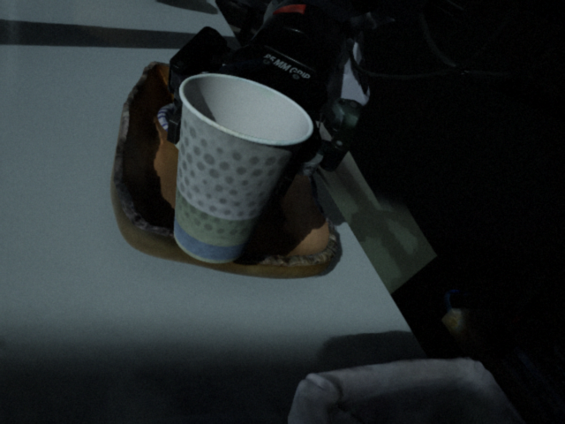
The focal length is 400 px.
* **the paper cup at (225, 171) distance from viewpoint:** 24 cm.
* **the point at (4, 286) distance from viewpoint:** 32 cm.
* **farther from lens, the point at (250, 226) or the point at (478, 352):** The point at (478, 352).
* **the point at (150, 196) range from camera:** 46 cm.
